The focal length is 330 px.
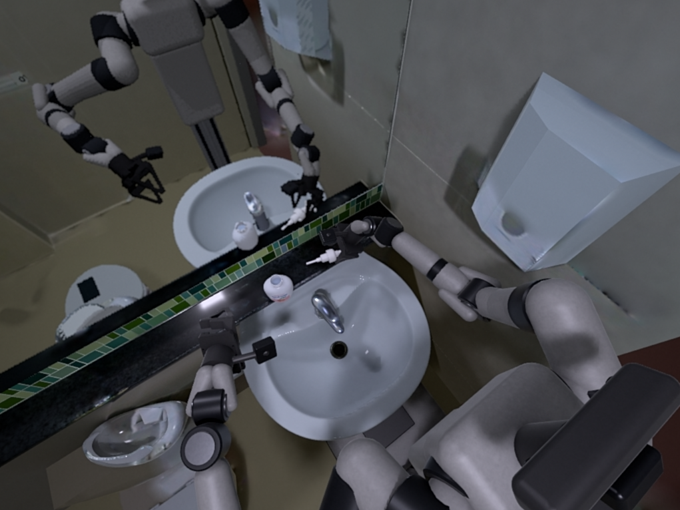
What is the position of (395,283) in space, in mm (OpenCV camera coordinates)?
(193, 98, 1124)

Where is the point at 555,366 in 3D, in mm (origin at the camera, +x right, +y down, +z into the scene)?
(308, 160, 467)

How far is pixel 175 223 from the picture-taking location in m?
0.72

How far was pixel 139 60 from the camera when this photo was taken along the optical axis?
1.538 ft

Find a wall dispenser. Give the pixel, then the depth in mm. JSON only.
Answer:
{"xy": [630, 132], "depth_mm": 447}

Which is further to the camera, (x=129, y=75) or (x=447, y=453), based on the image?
(x=129, y=75)

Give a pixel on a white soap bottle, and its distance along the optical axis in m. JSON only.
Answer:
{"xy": [280, 283], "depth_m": 0.937}

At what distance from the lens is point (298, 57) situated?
60.6 centimetres

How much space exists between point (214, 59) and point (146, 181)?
0.834ft

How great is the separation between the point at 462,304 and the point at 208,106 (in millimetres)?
656

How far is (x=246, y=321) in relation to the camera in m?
1.03

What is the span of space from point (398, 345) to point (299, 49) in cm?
88.2

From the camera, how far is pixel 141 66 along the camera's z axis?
476 millimetres

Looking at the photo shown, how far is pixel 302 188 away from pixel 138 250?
41.8cm

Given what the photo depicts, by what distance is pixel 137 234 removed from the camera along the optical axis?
687 mm

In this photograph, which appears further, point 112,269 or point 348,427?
point 348,427

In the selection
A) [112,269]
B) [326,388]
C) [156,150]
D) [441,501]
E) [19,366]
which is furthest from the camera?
[326,388]

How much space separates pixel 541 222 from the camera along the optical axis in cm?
53.2

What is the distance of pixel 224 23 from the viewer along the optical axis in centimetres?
49.6
